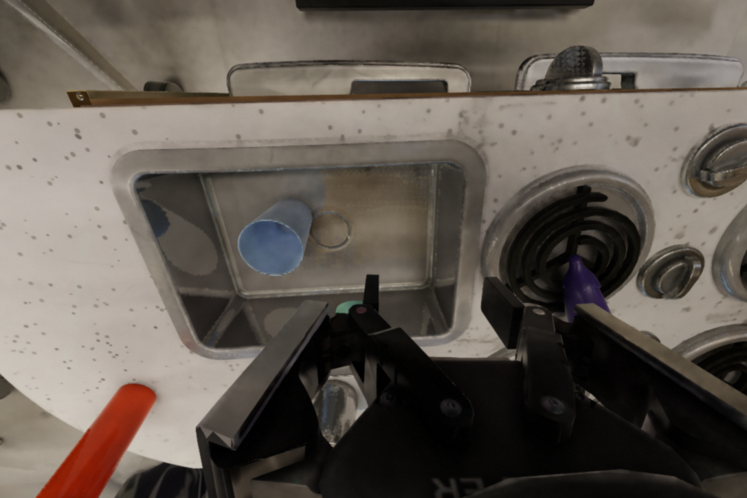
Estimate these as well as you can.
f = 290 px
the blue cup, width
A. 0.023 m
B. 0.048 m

B

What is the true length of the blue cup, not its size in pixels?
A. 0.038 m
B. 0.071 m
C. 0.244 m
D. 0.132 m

B

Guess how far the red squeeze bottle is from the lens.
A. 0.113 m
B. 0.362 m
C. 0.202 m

C

